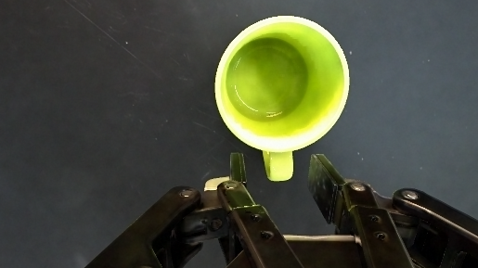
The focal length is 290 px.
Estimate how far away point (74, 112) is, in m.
0.289
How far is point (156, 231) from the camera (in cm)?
9.4
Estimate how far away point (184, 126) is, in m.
0.294
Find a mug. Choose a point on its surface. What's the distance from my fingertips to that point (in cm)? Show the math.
Where the fingertips would meet: pixel (275, 168), depth ≈ 17.0 cm
Mug: pixel (276, 88), depth ≈ 27.3 cm
Forward = object depth - fingertip depth = 27.3 - 17.0 = 10.3 cm
Right of the fingertips ≈ 1.8 cm
Down from the fingertips ≈ -6.7 cm
Total distance = √(forward² + right² + down²) = √(10.3² + 1.8² + (-6.7)²) = 12.4 cm
